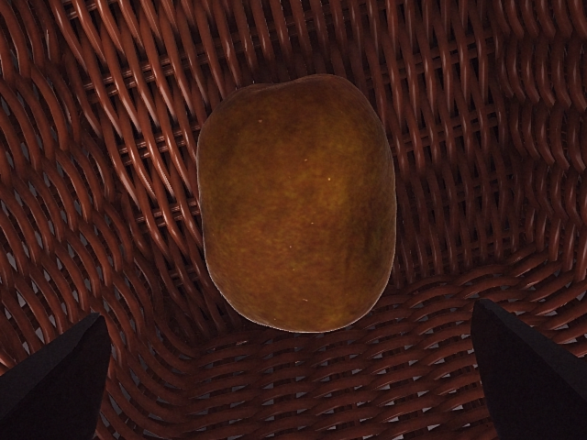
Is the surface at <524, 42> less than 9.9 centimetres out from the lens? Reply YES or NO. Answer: NO
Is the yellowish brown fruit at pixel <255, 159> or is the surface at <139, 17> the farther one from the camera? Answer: Probably the surface at <139, 17>.
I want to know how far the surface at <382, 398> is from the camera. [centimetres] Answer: Somewhere near 19.2 centimetres.
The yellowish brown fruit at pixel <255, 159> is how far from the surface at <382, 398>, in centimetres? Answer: Around 8.8 centimetres, point to point.
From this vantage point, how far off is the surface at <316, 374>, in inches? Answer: About 7.9 inches from the camera.
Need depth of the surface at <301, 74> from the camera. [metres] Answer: Maybe 0.186 metres.
